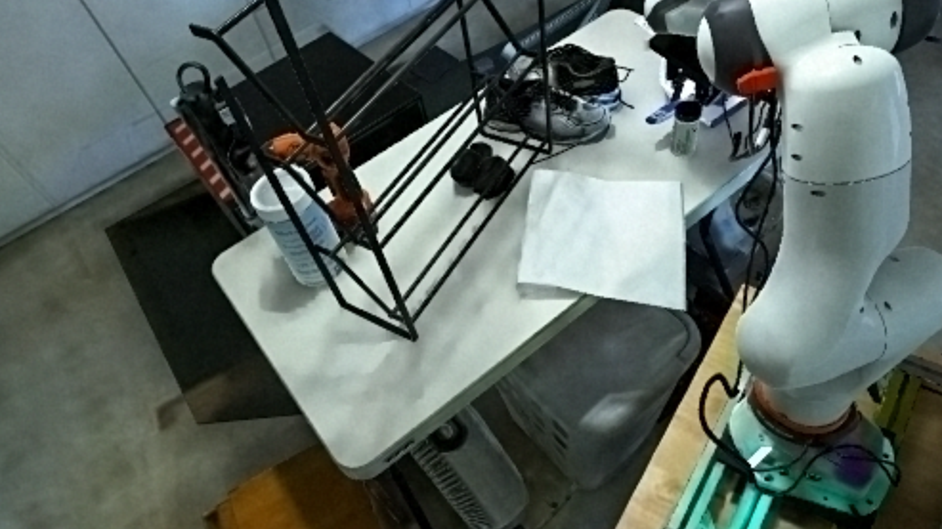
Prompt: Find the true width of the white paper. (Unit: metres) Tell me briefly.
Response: The white paper has a width of 0.29 m.

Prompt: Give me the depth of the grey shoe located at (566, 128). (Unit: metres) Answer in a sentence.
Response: Seen from the camera, the grey shoe located at (566, 128) lies at a depth of 1.29 m.

